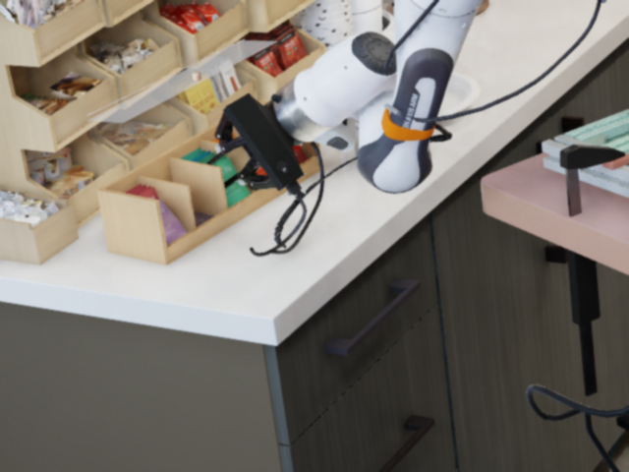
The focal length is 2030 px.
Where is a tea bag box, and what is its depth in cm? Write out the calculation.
Pixel: (164, 127)
Edge pixels: (158, 83), (234, 223)
Size in the image = √((234 − 158)² + (223 − 83)²) = 159 px
Real size ≈ 22.5 cm
Depth = focal length × real size ÷ size in the image = 2030 × 22.5 ÷ 159 = 287.3 cm
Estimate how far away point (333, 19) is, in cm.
340.7
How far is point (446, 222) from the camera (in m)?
3.020
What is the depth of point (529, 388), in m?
2.534
